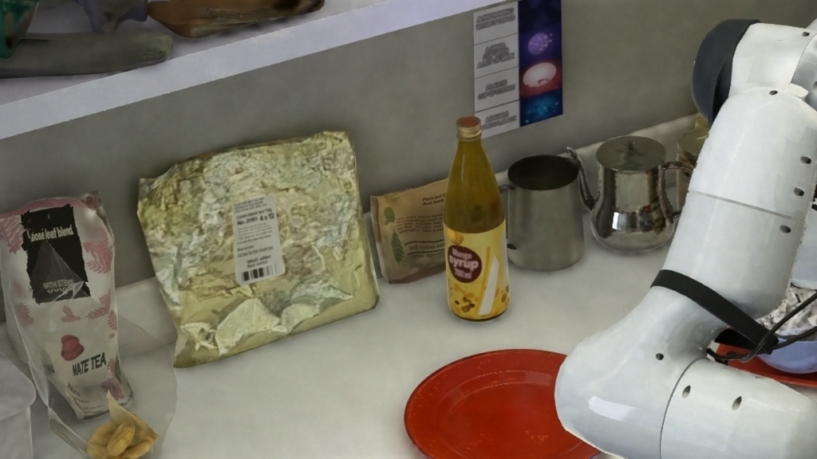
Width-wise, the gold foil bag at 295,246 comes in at 0.27 m.
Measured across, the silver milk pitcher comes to 0.09 m.
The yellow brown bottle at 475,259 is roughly 0.08 m across.
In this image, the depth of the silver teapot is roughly 3.16 m.
